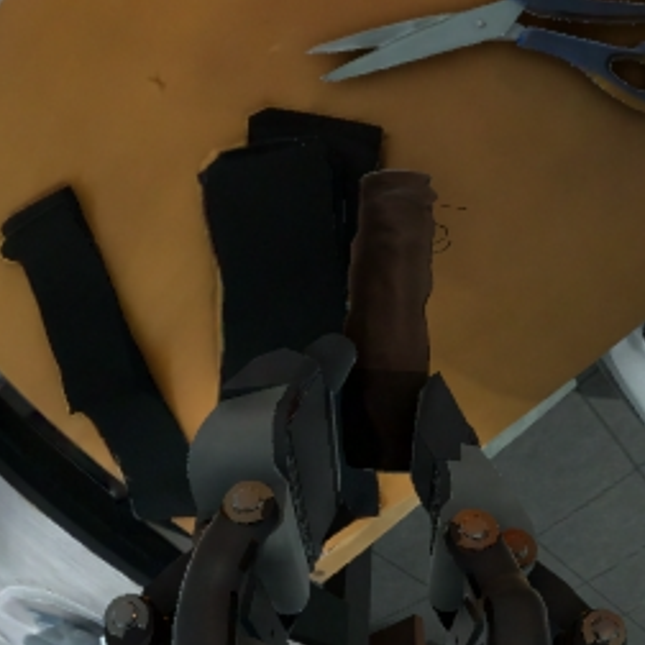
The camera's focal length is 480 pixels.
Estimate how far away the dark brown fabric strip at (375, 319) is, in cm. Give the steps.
True span: about 2.2 cm
Endpoints: (345, 318), (426, 322)
Apparent span = sqrt((426 - 345)^2 + (322 - 318)^2) = 81 px
Depth = focal length * true span / apparent span = 480 * 2.2 / 81 = 13.0 cm
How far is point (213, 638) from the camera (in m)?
0.06
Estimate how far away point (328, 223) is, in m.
0.23
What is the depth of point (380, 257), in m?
0.14
